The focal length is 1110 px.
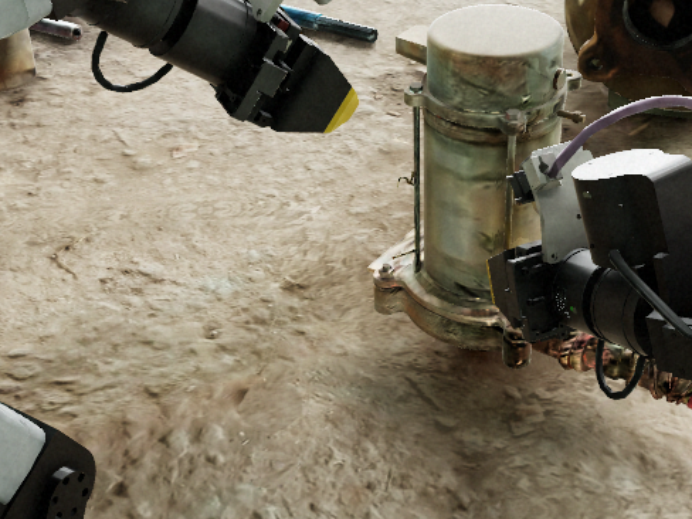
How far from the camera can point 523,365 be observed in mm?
898

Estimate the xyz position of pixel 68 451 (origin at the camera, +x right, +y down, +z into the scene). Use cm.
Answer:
(-17.4, 12.1, 69.8)

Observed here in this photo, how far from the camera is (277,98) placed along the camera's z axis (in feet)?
2.362

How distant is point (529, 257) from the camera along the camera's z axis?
0.762m

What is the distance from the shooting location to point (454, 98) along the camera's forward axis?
825 mm

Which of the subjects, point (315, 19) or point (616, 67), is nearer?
point (616, 67)

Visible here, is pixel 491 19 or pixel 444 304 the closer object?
pixel 491 19

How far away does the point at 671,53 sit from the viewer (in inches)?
47.75

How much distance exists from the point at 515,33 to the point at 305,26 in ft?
2.576

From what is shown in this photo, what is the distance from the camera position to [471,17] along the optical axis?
85.3 centimetres

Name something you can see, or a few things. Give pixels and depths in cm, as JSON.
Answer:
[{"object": "blue black cylinder", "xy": [326, 26], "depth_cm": 155.0}]

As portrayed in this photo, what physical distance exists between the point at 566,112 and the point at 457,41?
0.100 m

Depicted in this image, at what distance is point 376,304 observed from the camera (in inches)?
37.98

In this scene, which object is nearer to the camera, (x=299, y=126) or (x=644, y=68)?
(x=299, y=126)

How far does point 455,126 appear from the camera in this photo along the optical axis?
832mm

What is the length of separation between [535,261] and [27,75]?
0.925m

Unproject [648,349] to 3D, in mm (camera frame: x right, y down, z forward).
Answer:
(187, 56, 685)

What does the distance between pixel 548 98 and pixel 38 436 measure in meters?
0.435
